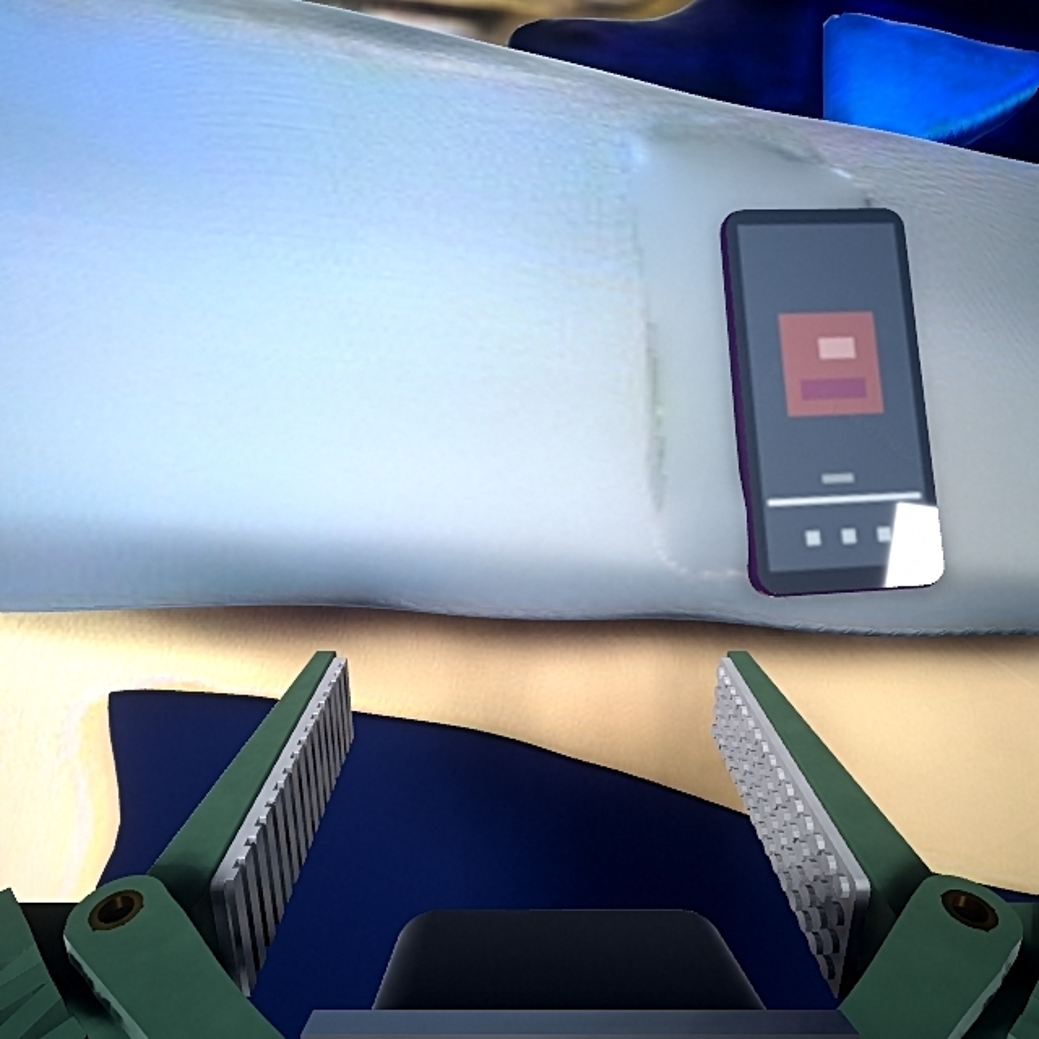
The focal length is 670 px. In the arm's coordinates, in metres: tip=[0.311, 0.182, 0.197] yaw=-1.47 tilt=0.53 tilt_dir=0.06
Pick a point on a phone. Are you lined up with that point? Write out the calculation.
Phone: pixel (814, 508)
Spot straight below the gripper: (514, 678)
Gap right in the picture ~ 0.109 m
Gap up in the picture ~ 0.059 m
Picture right, in the arm's axes = (cos(yaw), sin(yaw)) = (cos(-1.47), sin(-1.47)) = (0.101, -0.995)
Picture up, in the arm's axes = (-sin(yaw), cos(yaw)) = (0.995, 0.101)
Move = gap right * picture right + gap up * picture up = 0.109 * (0.101, -0.995) + 0.059 * (0.995, 0.101) = (0.070, -0.102) m
Goal = tip + move = (0.311, 0.182) + (0.070, -0.102) = (0.381, 0.080) m
Distance to move = sqrt(0.070**2 + (-0.102)**2) = 0.124 m
Lined up (within 0.02 m)? 0.124 >= 0.02, so no
